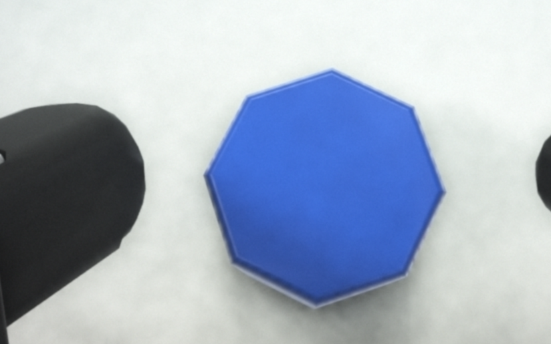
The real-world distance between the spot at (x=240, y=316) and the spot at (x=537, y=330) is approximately 5.0 centimeters.
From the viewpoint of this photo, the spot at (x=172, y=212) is 13.1 centimeters away.
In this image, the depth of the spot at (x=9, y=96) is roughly 13.6 centimeters.
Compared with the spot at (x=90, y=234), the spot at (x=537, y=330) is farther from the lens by 3.7 centimeters.
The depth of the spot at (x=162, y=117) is 13.4 centimeters.
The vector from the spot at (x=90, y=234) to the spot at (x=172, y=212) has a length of 4.4 centimeters.
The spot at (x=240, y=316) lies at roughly 12.7 centimeters from the camera.
